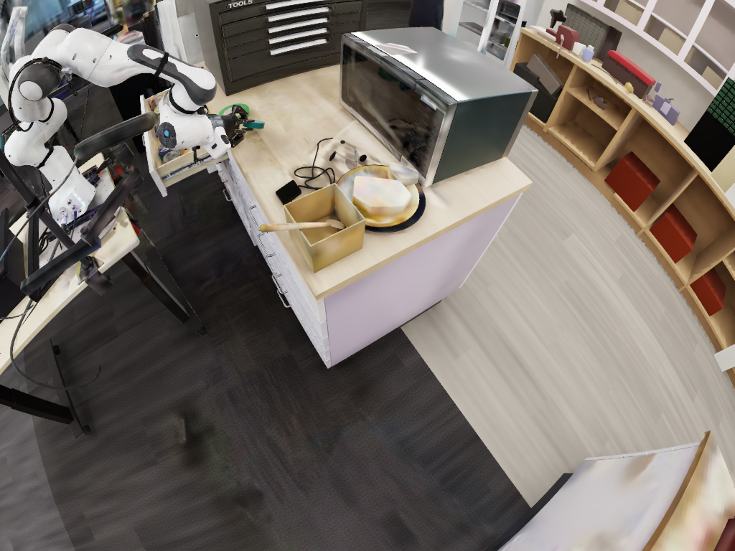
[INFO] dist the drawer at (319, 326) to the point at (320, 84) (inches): 38.2
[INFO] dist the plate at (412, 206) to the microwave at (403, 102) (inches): 11.1
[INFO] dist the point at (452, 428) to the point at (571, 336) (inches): 36.9
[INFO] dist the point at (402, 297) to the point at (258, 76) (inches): 41.9
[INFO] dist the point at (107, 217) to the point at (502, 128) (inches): 39.3
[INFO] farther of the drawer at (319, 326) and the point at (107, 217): drawer at (319, 326)
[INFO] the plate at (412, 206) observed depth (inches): 32.4
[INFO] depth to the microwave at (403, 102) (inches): 30.1
